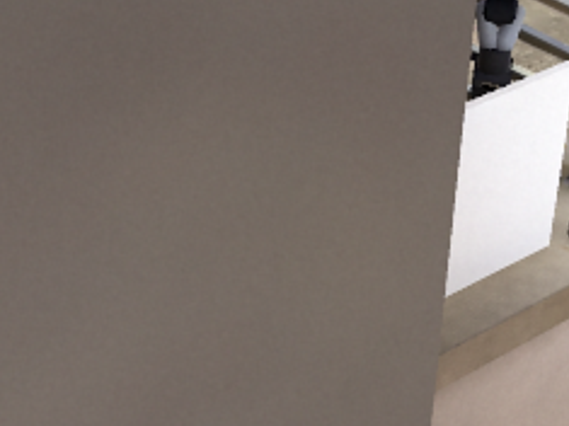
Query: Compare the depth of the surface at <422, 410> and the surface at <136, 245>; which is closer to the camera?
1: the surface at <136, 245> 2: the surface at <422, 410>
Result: 1: the surface at <136, 245>
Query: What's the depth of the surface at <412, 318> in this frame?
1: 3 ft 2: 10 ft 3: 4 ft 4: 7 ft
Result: 4: 7 ft
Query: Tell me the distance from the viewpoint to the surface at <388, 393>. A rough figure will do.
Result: 7 ft
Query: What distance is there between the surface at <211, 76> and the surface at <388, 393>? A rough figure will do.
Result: 2 ft
